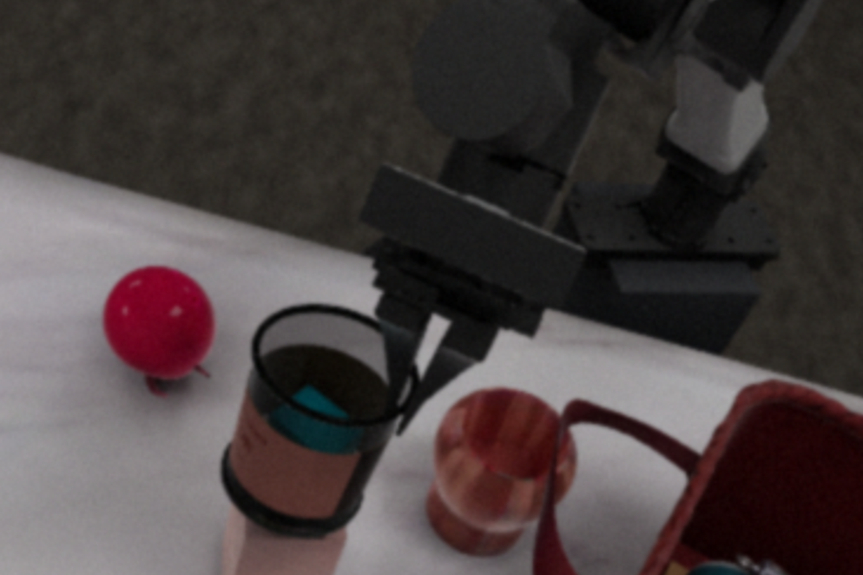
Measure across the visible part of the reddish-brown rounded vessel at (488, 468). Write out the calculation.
Actual size ≈ 12.1 cm
Edge pixels: (470, 555), (506, 386)
Apparent size = √((506 − 470)² + (555 − 386)²) = 173 px
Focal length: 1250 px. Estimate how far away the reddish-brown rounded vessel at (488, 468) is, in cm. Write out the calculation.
Distance from the camera = focal length × actual size ÷ apparent size = 1250 × 12.1 ÷ 173 = 87.4 cm
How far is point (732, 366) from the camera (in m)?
1.068
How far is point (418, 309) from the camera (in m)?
0.565
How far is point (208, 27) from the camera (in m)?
2.379
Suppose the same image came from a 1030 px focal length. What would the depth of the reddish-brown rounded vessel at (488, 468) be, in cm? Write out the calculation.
Distance from the camera = focal length × actual size ÷ apparent size = 1030 × 12.1 ÷ 173 = 72.0 cm
